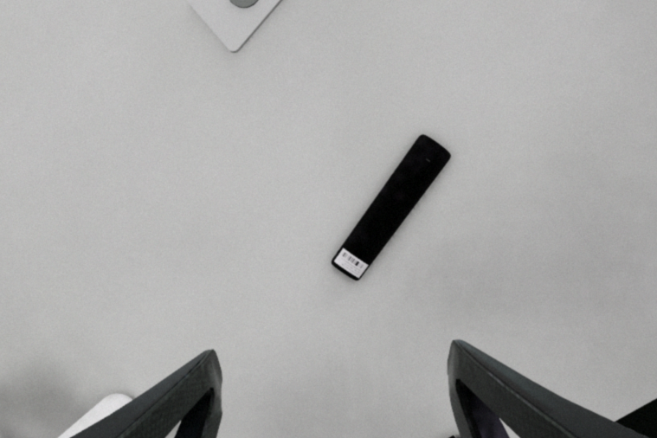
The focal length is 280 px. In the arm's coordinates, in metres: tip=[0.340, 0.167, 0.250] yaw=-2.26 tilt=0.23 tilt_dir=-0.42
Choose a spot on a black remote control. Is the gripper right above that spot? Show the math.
Black remote control: at (426, 157)
Spot straight below the gripper: (339, 250)
Offset right in the image ≈ 0.082 m
Offset up in the image ≈ 0.084 m
Image right, in the arm's axes = (cos(yaw), sin(yaw)) = (cos(-2.26), sin(-2.26)) = (-0.636, -0.772)
Image up, in the arm's axes = (-sin(yaw), cos(yaw)) = (0.772, -0.636)
Move = offset right × image right + offset up × image up = 0.082 × (-0.636, -0.772) + 0.084 × (0.772, -0.636) = (0.013, -0.117) m
Target = tip + move = (0.340, 0.167) + (0.013, -0.117) = (0.353, 0.050) m
Distance to move = √(0.013² + (-0.117)²) = 0.118 m
Lined up (within 0.02 m)? 0.118 ≥ 0.02, so no
